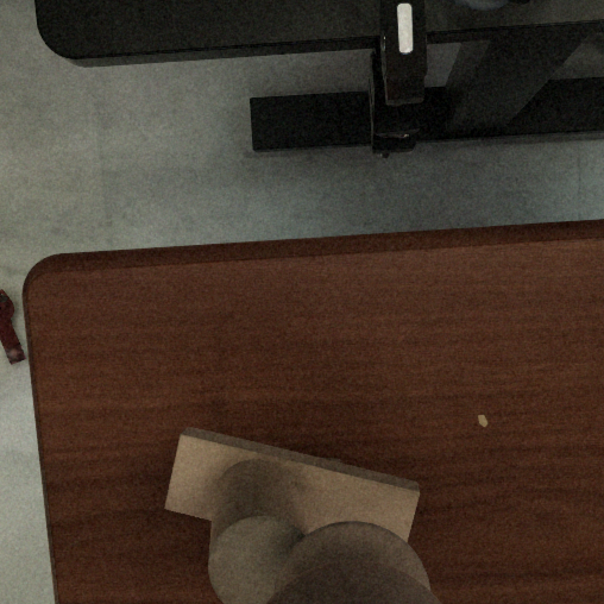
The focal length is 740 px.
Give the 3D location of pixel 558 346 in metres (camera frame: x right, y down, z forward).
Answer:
(0.105, 0.019, 0.299)

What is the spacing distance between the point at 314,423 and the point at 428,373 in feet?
0.171

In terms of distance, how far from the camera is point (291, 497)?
9.22 inches

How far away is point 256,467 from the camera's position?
0.834 feet

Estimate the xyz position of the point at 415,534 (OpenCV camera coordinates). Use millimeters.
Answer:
(48, 99, 307)

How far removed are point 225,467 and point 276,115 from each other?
81.1 cm

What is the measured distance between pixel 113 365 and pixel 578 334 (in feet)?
0.635

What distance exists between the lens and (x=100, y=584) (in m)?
0.320

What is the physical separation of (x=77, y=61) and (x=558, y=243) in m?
0.227

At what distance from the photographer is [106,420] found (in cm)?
31.7

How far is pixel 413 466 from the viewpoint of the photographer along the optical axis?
306 mm

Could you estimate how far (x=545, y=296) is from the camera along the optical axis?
29.9 centimetres

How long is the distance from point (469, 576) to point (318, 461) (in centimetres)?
9.3

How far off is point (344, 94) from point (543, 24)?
701 millimetres

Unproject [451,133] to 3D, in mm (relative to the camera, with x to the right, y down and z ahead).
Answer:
(200, -222, 998)

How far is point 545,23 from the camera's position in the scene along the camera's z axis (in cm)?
32.6

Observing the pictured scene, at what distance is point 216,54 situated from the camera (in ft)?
1.139

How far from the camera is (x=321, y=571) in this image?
5.98 inches
